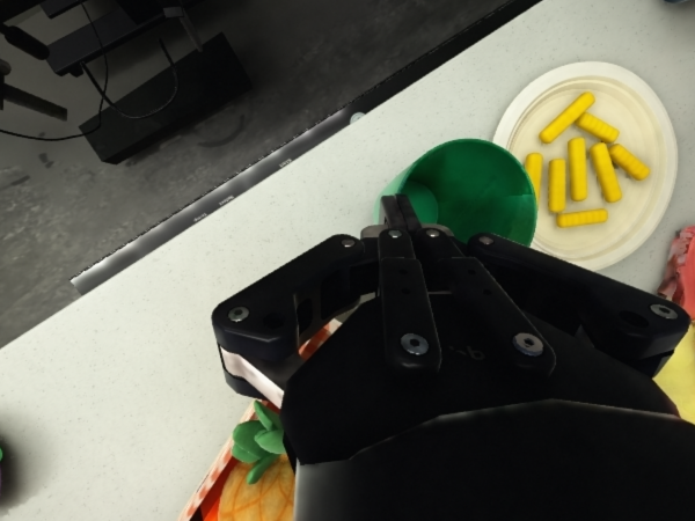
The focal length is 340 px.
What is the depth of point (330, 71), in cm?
110.6
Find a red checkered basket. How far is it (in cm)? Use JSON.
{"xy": [227, 455], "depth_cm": 19.0}
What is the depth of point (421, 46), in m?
1.133
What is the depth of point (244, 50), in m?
1.068
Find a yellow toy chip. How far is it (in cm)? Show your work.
Pixel: (627, 158)
Endpoints: (609, 147), (646, 177)
Size in the image = sqrt((646 - 609)^2 + (177 - 147)^2) = 48 px
Actual size ≈ 4.3 cm
Distance = focal length * actual size / size in the image = 340 * 4.3 / 48 = 30.5 cm
